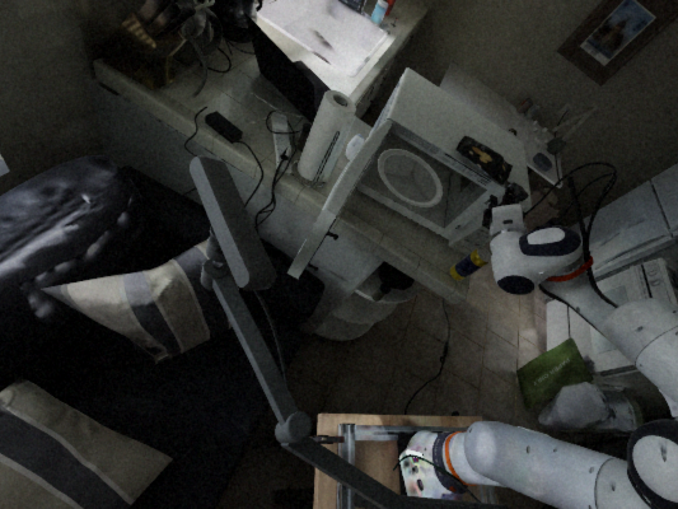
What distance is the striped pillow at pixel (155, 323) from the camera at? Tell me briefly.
Roughly 914 mm.
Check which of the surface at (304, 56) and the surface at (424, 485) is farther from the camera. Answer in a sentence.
It's the surface at (304, 56).
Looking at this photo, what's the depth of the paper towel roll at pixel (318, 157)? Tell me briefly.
1002 mm, roughly.
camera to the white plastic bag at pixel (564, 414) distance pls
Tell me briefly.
Approximately 1849 mm.
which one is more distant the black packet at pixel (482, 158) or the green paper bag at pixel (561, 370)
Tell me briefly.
The green paper bag, I'd say.
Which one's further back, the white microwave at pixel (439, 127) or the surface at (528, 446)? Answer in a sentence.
The white microwave at pixel (439, 127) is further away.
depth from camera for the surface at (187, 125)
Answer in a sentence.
It's 1036 mm away.
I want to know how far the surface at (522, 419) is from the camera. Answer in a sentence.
The camera is 2049 mm from the surface at (522, 419).
